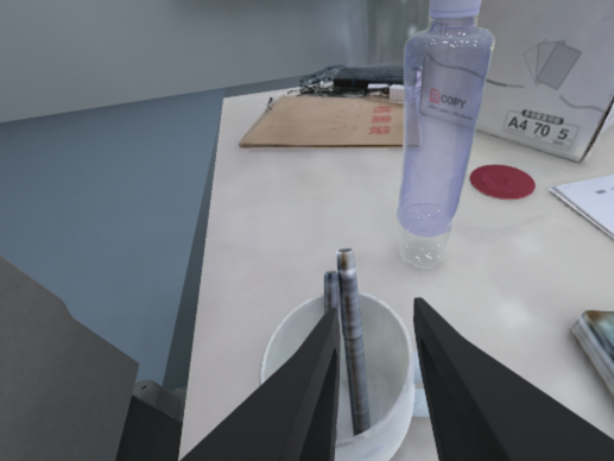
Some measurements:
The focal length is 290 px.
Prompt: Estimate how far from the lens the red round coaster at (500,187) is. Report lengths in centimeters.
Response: about 36.6 centimeters

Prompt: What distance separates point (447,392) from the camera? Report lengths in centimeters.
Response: about 8.2 centimeters

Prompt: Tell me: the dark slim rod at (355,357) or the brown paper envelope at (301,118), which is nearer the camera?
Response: the dark slim rod

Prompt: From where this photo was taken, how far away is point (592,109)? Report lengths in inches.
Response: about 13.0 inches

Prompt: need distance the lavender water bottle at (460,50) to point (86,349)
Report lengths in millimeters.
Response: about 423 millimeters

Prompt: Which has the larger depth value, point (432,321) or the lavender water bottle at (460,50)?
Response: the lavender water bottle at (460,50)

